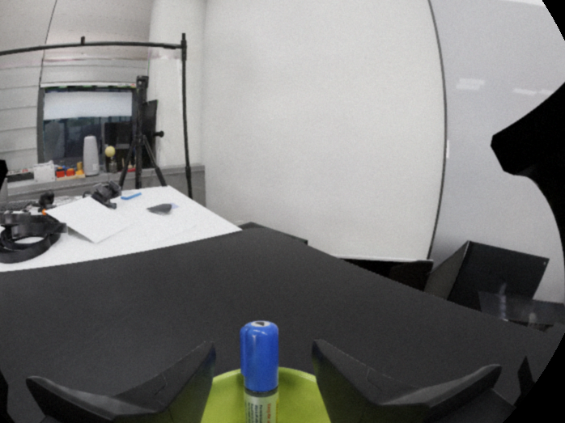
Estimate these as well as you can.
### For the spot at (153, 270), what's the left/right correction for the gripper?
The side-to-side move that centers the gripper on the spot at (153, 270) is 18.1 centimetres left.

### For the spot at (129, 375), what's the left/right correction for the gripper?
The side-to-side move that centers the gripper on the spot at (129, 375) is 12.8 centimetres left.

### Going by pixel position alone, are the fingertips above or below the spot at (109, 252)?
In the photo, the fingertips are below the spot at (109, 252).

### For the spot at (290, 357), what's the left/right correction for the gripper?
The side-to-side move that centers the gripper on the spot at (290, 357) is 3.3 centimetres right.

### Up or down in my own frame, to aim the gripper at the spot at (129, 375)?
In the gripper's own frame, the vertical direction toward the spot at (129, 375) is down.

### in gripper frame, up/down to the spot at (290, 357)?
On the wrist cam picture, the spot at (290, 357) is away from where the fingers aim, vertically, by 9.9 centimetres down.

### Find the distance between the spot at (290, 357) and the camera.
The range from the camera to the spot at (290, 357) is 20.0 centimetres.

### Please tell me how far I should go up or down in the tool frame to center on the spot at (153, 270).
The up/down move of the end effector in its own frame that lines it up with the spot at (153, 270) is 6.0 centimetres down.

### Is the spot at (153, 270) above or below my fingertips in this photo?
The spot at (153, 270) appears above the fingertips in the photo.

